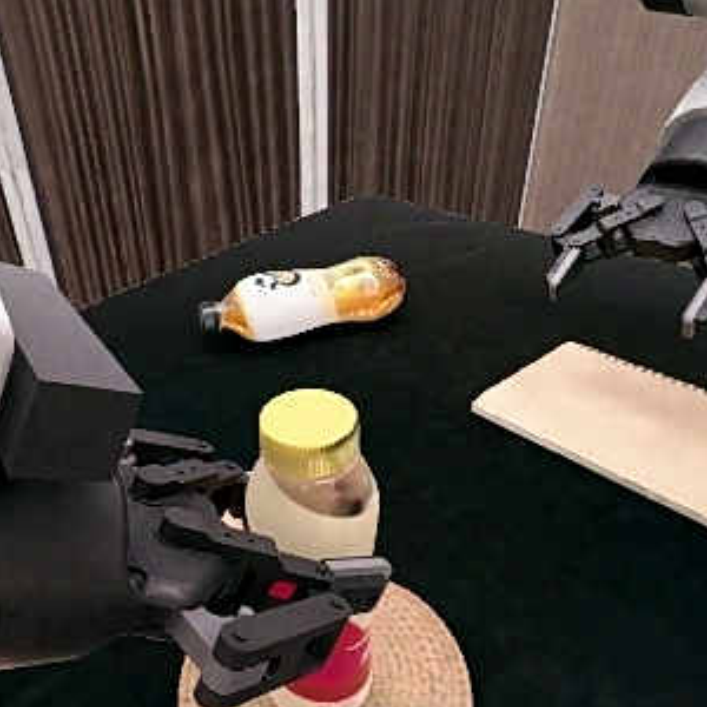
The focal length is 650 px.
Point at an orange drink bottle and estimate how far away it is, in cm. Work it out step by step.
Position in the image: (250, 314)
Edges: (217, 314), (404, 283)
Apparent size = √((404 − 217)² + (314 − 283)²) = 190 px
Real size ≈ 19.8 cm
Depth = focal length × real size / apparent size = 650 × 19.8 / 190 = 67.7 cm
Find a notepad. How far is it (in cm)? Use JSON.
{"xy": [609, 434], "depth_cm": 51.9}
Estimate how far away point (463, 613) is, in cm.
39.9
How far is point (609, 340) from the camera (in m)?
0.656
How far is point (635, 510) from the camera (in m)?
0.463
